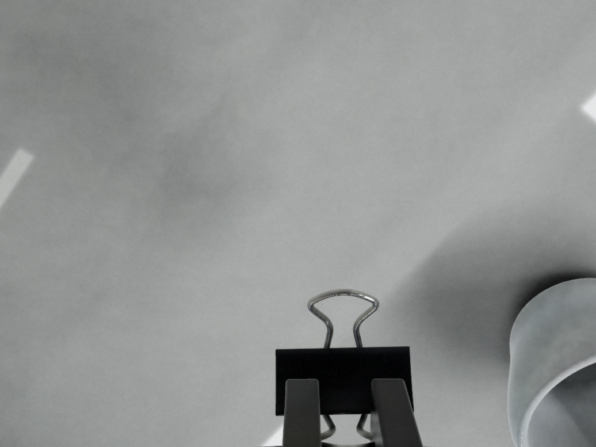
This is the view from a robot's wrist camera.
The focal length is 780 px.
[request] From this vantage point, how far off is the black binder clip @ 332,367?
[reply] Roughly 18.5 centimeters.
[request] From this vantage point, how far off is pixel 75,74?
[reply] Roughly 22.2 centimeters.
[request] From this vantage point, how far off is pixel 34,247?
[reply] Roughly 25.2 centimeters.
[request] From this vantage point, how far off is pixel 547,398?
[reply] Roughly 26.6 centimeters.
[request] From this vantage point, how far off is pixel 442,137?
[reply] Roughly 23.3 centimeters.
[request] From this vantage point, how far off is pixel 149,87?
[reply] Roughly 22.4 centimeters.
